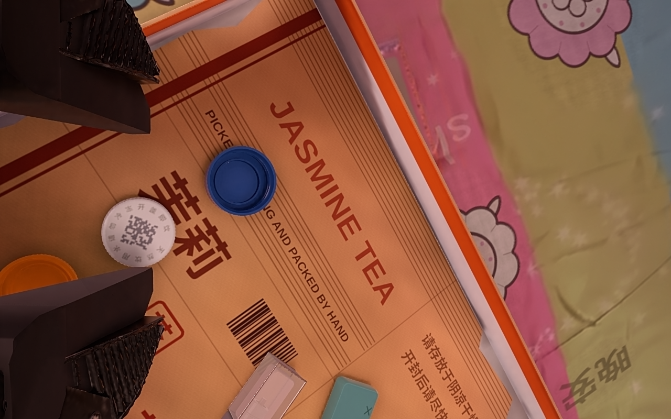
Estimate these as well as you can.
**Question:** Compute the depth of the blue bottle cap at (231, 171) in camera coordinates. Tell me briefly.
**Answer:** 24.7 centimeters.

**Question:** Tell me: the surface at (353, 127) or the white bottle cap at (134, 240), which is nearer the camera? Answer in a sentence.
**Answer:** The white bottle cap at (134, 240) is in front.

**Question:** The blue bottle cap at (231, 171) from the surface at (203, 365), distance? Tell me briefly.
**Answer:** Just about 9.4 centimeters.

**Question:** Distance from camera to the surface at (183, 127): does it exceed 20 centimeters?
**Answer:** Yes.

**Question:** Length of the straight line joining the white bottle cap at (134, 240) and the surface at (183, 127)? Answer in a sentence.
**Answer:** I'd say 5.7 centimeters.

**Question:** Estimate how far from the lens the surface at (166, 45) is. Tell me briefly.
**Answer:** Around 23.7 centimeters.

